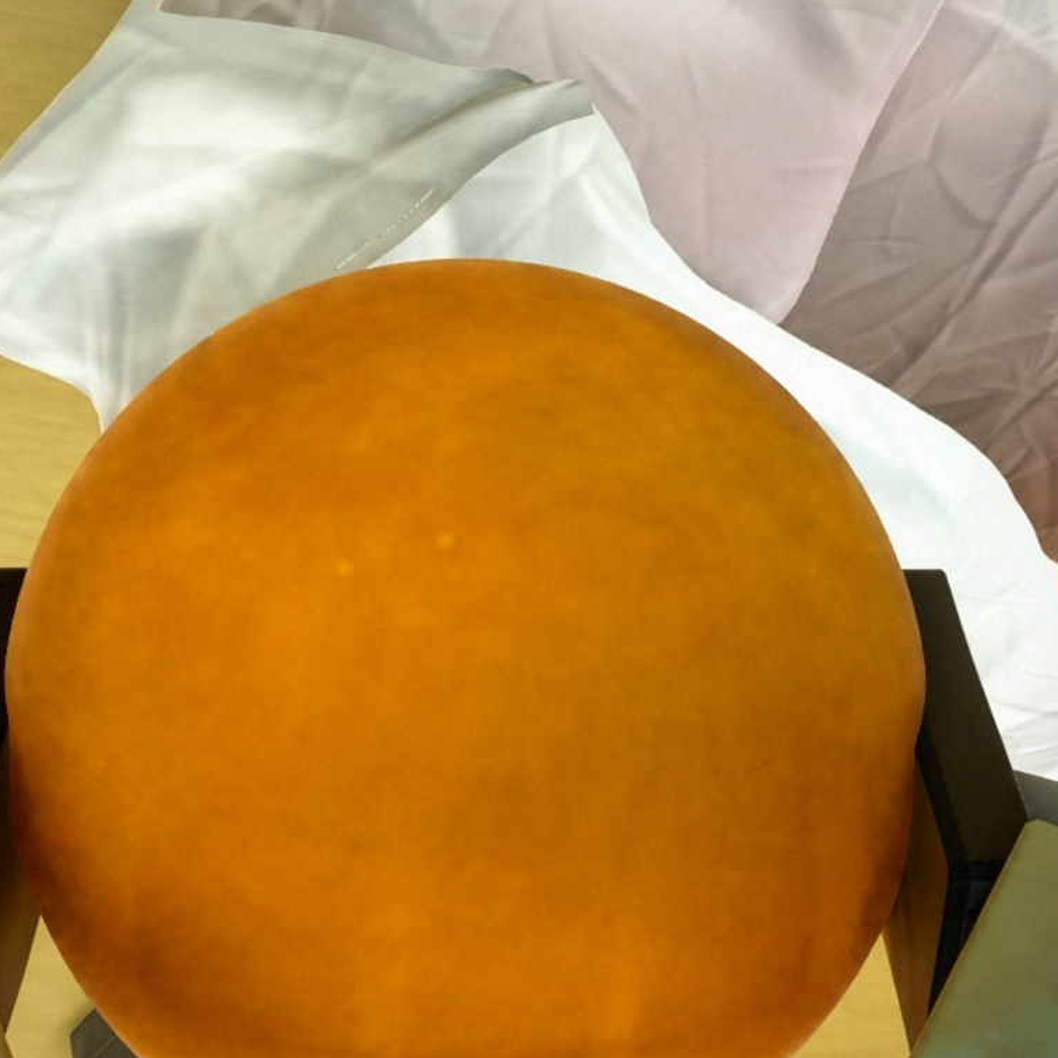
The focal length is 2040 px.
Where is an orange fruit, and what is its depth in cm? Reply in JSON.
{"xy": [347, 626], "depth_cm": 13.2}
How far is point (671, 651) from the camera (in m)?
0.13
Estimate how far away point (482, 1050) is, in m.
0.14
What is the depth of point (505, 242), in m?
0.25
